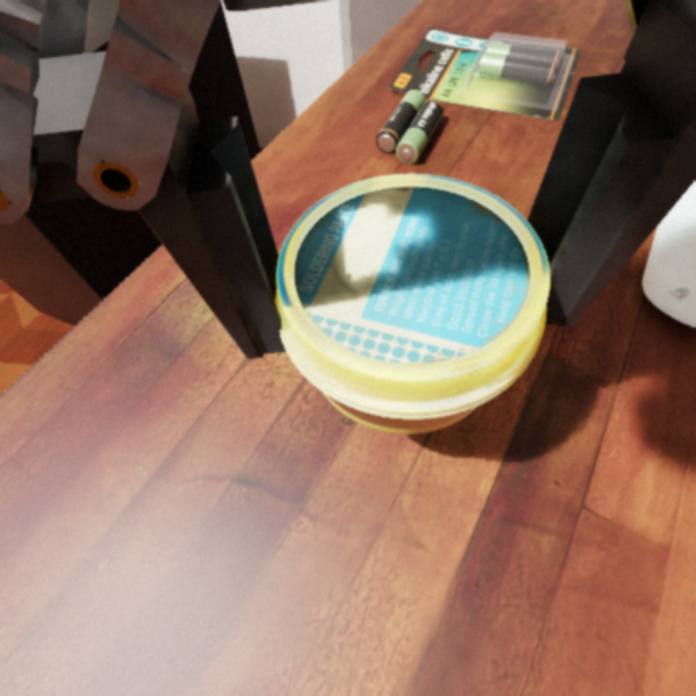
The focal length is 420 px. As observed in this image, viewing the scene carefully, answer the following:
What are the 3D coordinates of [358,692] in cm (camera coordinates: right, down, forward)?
(0.3, 10.3, 12.5)

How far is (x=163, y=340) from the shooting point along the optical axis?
0.645 feet

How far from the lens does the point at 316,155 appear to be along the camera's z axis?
0.262 metres

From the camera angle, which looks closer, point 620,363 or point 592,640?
point 592,640

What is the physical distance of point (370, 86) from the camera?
300 millimetres

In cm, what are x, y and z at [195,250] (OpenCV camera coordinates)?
(-2.9, -1.9, 8.1)

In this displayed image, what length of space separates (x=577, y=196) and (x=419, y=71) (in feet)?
0.875

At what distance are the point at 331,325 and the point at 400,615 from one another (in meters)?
0.101

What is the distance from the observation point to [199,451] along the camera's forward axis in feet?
0.548

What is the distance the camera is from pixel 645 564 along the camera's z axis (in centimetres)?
13.7

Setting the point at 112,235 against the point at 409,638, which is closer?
the point at 409,638

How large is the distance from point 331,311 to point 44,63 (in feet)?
0.220

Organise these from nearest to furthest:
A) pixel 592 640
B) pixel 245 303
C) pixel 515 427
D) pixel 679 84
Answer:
pixel 679 84
pixel 245 303
pixel 592 640
pixel 515 427

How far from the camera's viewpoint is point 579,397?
16.9cm

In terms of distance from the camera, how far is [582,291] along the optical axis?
0.335 feet

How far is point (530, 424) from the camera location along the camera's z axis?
164 mm

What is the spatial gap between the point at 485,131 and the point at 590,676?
27.2cm
